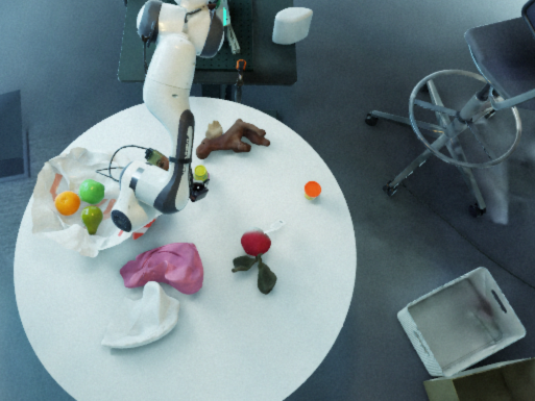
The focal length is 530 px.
Compute the norm of the vector from the plush radish at <252, 236> to the white crumpled sheet at <143, 328>. Report lengths in m. Roughly is fine. Reply in plain English.
The distance is about 0.4m.
Estimate the distance from the camera to the bin at <465, 328>. Report lengths in m. Roughly is fine. Reply in plain English.
2.2m.
Longest visible extent of the white crumpled sheet at <143, 328>, in m? Roughly is fine. Reply in plain English.
around 0.2m
I need to know which of the brown toy at <235, 143> and the tall seat at <517, 52> is farther from the camera. Reply in plain English.
Farther: the tall seat
